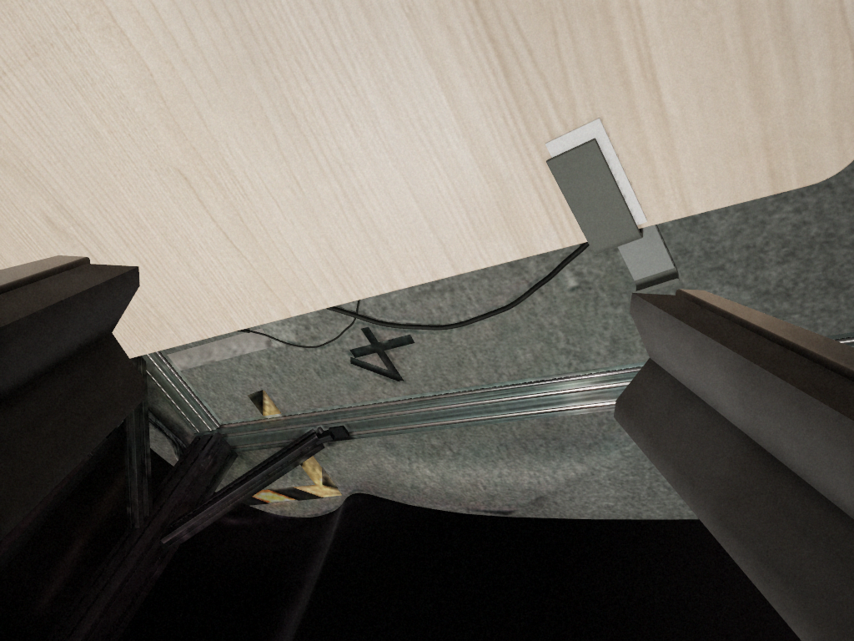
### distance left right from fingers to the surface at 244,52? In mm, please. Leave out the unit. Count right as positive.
-55

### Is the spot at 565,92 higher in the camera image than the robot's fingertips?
yes

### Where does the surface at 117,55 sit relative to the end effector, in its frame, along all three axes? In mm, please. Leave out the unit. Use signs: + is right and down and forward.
(-111, -68, 175)

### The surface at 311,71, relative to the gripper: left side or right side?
left

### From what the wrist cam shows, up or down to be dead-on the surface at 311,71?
up

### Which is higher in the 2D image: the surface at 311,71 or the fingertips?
the surface at 311,71

